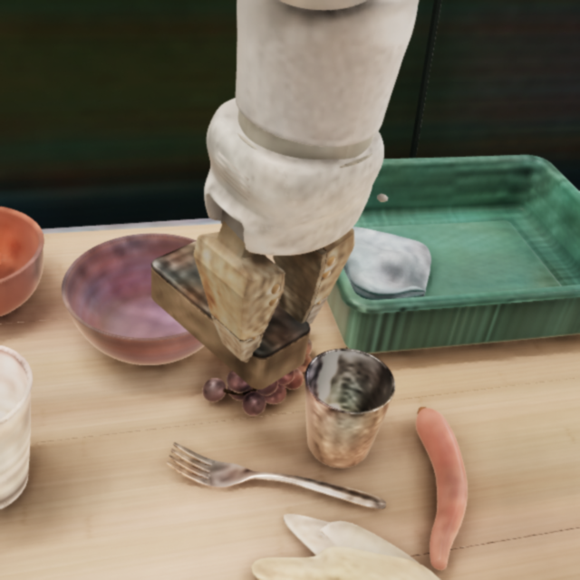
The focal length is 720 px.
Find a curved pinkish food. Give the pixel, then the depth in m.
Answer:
(435, 429), 0.594 m

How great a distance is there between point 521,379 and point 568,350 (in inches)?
2.95

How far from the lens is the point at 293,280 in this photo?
477mm

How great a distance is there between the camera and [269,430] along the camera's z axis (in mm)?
611

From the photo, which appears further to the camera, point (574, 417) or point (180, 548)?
point (574, 417)

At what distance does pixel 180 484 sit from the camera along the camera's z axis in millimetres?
562

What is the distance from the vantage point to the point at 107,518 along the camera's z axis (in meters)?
0.534

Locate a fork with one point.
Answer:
[221, 470]

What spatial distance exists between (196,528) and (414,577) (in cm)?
16.1

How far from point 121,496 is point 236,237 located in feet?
0.830

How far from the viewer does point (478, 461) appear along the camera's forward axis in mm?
604

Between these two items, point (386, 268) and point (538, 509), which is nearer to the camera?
point (538, 509)

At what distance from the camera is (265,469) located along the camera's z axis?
1.902ft

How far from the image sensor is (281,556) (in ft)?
1.710

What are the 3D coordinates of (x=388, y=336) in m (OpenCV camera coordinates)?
(0.092, 0.044, 0.675)

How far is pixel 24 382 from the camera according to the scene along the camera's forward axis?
1.680ft

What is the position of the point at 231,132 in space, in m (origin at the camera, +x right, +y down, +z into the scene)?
(-0.030, -0.081, 0.373)

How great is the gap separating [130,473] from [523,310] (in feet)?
1.282

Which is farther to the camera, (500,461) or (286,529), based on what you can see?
(500,461)
